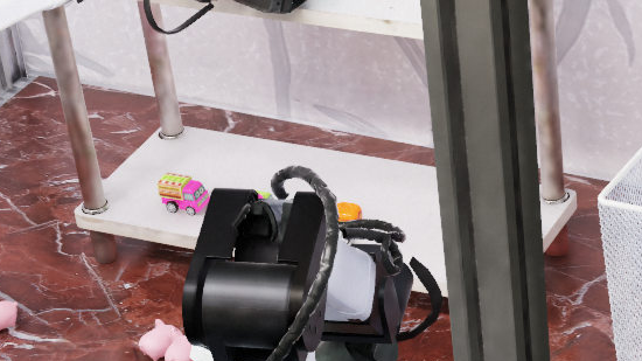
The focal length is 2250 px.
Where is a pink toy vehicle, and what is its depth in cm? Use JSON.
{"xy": [169, 186], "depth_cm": 234.2}
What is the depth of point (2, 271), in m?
2.42
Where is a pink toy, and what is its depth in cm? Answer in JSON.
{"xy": [156, 344], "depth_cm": 224.9}
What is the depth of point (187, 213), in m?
2.35
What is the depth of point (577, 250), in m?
2.35
